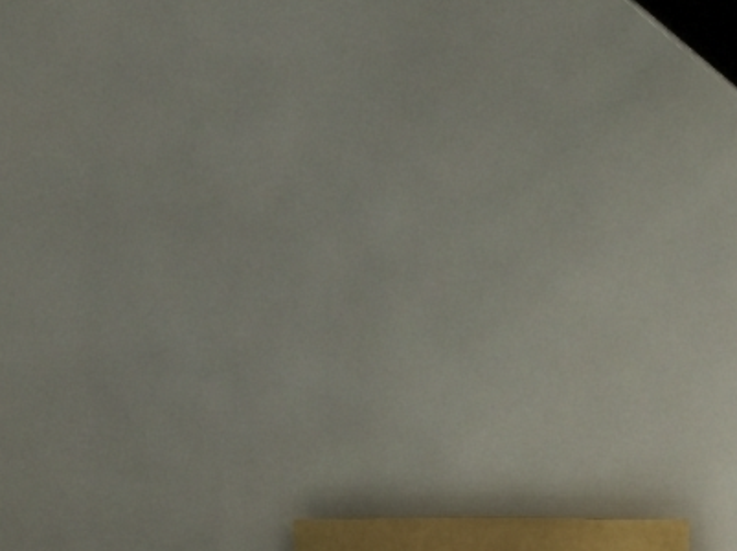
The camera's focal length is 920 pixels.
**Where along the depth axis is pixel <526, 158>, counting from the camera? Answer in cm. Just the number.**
13.8

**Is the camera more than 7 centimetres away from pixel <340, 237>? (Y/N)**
Y

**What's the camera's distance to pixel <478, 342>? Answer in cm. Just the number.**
14.0

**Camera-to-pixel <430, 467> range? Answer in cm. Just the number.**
14.2

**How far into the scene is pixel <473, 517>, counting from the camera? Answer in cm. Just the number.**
13.8

